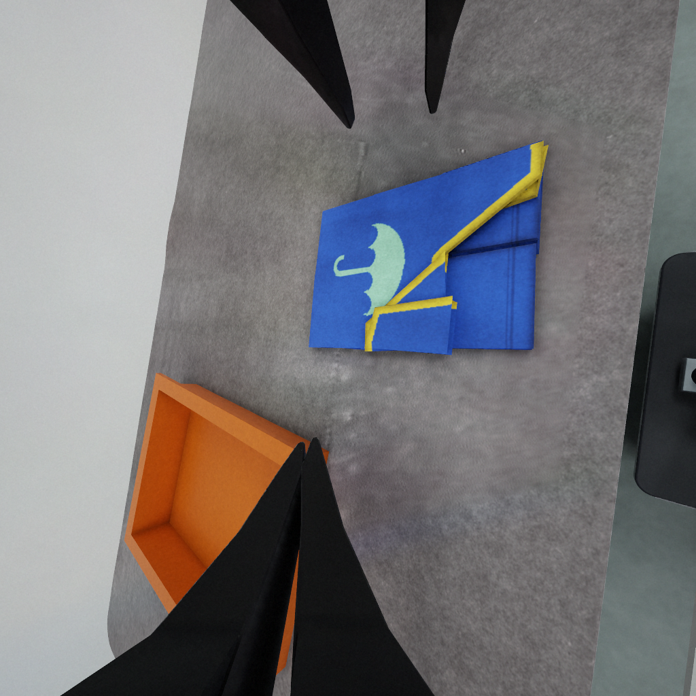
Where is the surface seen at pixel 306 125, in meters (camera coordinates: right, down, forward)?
(-0.059, -0.313, 0.441)

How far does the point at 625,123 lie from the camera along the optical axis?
0.732 ft

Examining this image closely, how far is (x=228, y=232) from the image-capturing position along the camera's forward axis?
0.54m

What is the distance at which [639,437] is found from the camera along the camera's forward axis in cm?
63.7

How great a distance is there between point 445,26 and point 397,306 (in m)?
0.19

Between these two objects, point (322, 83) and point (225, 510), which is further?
point (225, 510)

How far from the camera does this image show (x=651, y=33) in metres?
0.22

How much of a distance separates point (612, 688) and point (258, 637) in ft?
3.84

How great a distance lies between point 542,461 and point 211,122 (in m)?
0.78

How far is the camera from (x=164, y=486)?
0.53m

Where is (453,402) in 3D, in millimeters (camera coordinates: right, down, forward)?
(92, 48, 276)

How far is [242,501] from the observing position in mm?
431

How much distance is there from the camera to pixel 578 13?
24.9 centimetres

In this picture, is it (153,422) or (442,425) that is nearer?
(442,425)

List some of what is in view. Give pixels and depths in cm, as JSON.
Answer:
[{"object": "shirt", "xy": [425, 246], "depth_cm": 28.8}]

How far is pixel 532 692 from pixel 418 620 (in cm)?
8.7

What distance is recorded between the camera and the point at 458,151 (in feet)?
0.98

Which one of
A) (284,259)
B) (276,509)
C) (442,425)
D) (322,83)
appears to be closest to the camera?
(276,509)
